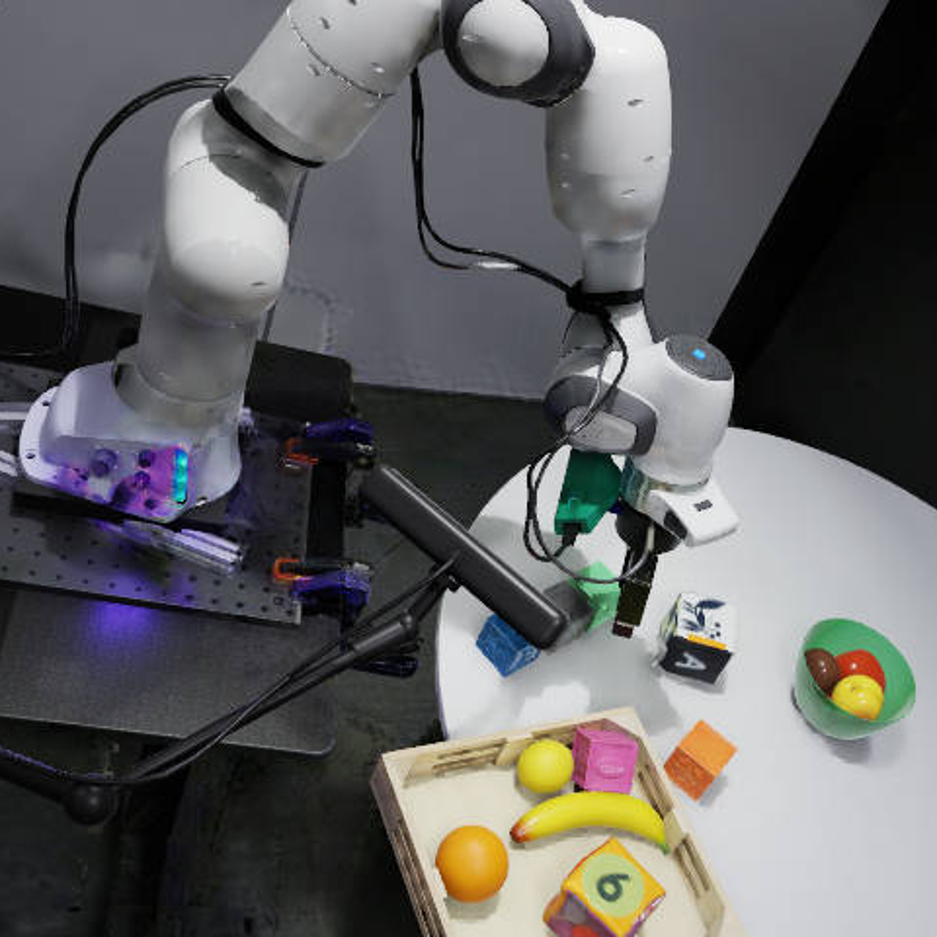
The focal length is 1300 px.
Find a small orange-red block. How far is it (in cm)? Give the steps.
Location: (693, 768)
Edge pixels: (677, 785), (719, 734)
Span in pixels = √((719 − 677)² + (785 − 734)²) = 66 px
Actual span ≈ 7.3 cm
Depth = focal length × actual span ÷ span in pixels = 1300 × 7.3 ÷ 66 = 143.8 cm
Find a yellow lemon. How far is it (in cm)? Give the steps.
Location: (549, 775)
Edge pixels: (517, 766), (573, 766)
Span in pixels = 573 − 517 = 56 px
Actual span ≈ 5.9 cm
Depth = focal length × actual span ÷ span in pixels = 1300 × 5.9 ÷ 56 = 137.0 cm
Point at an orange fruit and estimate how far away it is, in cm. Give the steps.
Location: (459, 859)
Edge pixels: (458, 828), (487, 898)
Span in pixels = √((487 − 458)² + (898 − 828)²) = 76 px
Actual span ≈ 7.1 cm
Depth = focal length × actual span ÷ span in pixels = 1300 × 7.1 ÷ 76 = 121.4 cm
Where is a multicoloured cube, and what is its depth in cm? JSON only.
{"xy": [590, 898], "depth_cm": 122.7}
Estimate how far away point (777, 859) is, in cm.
143.7
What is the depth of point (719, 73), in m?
2.46
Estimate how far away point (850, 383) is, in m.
2.71
